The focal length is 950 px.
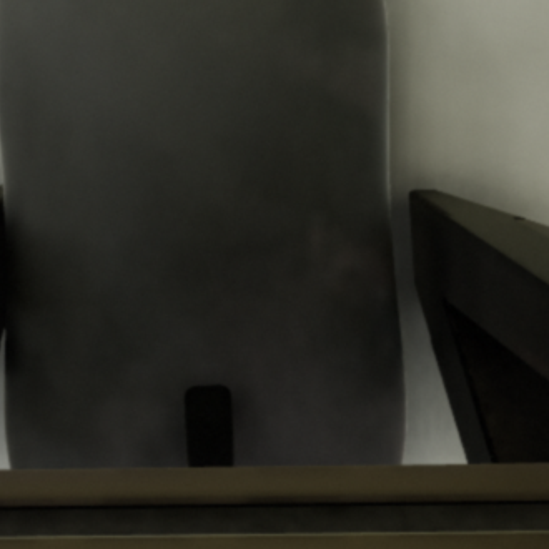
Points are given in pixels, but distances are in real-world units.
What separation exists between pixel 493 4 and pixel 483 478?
108mm

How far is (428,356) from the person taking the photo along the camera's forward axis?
0.17m

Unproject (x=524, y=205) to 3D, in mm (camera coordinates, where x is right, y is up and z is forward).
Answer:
(45, 13, 174)

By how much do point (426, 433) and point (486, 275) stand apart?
0.161 feet

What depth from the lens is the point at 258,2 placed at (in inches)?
5.24

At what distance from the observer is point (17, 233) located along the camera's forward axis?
140 millimetres

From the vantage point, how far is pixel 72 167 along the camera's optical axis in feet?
0.43

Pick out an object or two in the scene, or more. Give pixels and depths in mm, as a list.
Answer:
- mouse (222, 34): 131 mm

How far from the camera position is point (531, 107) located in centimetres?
17.2

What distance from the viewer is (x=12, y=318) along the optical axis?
0.14 metres

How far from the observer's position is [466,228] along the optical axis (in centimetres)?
14.2

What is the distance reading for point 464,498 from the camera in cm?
8.7

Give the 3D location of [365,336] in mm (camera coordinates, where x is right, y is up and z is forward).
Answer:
(13, -9, 146)
